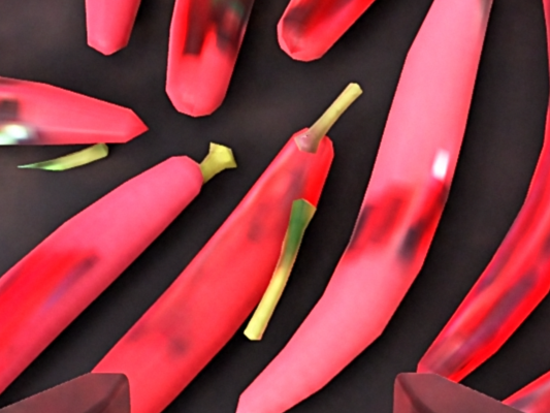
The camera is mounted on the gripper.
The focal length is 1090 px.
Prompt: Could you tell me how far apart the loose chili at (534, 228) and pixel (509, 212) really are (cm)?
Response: 1.5 cm.

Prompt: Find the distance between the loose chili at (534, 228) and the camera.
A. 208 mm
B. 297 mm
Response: A.

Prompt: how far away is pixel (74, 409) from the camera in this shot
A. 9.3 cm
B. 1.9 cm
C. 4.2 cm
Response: A.

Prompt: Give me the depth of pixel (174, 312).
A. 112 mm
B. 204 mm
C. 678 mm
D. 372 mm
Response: B.

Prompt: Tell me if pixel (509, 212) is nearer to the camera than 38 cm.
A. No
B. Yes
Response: B.

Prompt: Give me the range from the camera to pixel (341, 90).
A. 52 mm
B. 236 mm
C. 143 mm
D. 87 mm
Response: B.

